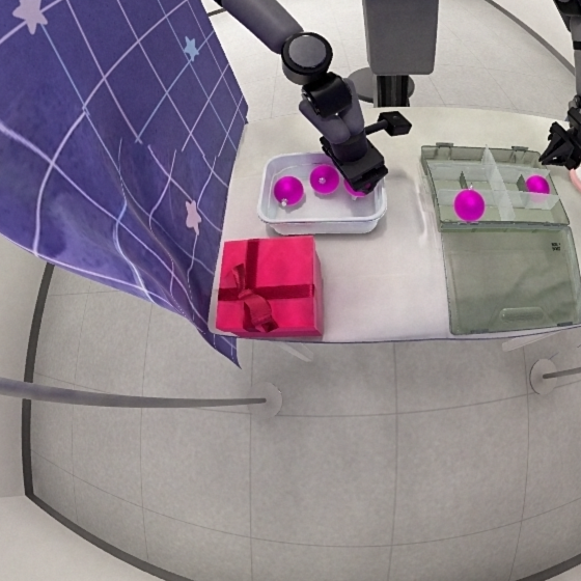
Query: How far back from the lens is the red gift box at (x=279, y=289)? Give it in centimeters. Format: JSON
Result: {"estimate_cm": 41.8}
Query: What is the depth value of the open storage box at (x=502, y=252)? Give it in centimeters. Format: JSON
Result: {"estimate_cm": 42.6}
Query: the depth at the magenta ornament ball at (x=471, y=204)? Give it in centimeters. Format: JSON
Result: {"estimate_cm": 41.5}
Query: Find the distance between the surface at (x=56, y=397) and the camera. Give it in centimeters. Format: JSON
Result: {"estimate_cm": 29.6}
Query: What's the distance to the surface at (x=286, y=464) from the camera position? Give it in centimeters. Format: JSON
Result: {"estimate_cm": 108.0}
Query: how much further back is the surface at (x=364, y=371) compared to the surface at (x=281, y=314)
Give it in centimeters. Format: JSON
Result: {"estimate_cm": 73.6}
